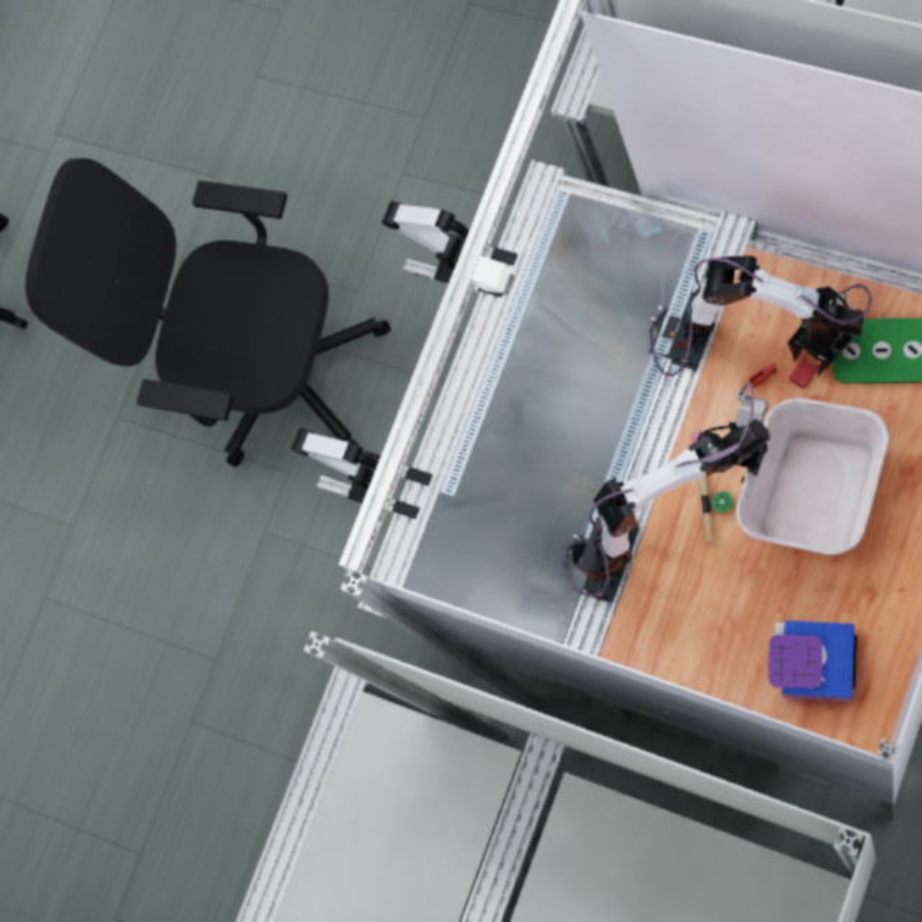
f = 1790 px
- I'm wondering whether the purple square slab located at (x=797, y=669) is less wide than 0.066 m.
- nope
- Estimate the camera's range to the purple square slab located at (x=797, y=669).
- 4.06 m
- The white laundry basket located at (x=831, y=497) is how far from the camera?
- 4.23 m
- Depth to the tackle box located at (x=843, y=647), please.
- 4.05 m
